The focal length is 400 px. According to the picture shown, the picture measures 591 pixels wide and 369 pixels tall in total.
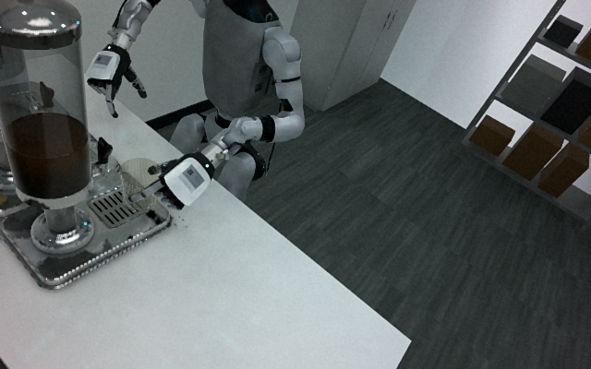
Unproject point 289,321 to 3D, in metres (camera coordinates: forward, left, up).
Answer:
(0.879, 0.013, -0.303)

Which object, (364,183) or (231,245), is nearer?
(231,245)

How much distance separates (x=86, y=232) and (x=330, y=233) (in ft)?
4.60

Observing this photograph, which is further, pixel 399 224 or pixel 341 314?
pixel 399 224

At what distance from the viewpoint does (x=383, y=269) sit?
2.01 meters

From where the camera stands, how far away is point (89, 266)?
82.4cm

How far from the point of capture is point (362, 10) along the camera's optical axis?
2.38 metres

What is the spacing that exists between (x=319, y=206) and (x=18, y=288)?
5.229ft

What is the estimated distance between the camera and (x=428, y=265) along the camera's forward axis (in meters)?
2.13

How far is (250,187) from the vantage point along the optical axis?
2161 mm

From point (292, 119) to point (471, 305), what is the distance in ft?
5.09

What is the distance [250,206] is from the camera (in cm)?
206.5

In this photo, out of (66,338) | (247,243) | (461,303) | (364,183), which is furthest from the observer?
(364,183)

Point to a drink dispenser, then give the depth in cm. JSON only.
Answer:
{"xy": [59, 210], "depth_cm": 77.2}

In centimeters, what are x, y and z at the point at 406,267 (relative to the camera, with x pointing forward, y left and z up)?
(207.3, -58.0, -43.1)

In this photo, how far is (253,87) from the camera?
3.531 feet

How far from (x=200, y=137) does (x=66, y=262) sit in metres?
0.61

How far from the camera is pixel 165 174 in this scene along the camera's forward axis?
847mm
